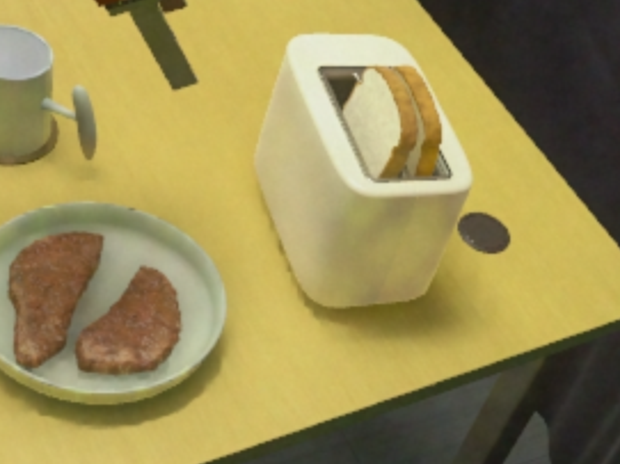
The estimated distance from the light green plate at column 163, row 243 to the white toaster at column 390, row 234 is 21.1 centimeters.
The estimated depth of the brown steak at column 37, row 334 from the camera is 106.0 centimeters.
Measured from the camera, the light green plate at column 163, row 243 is 116.5 centimeters away.
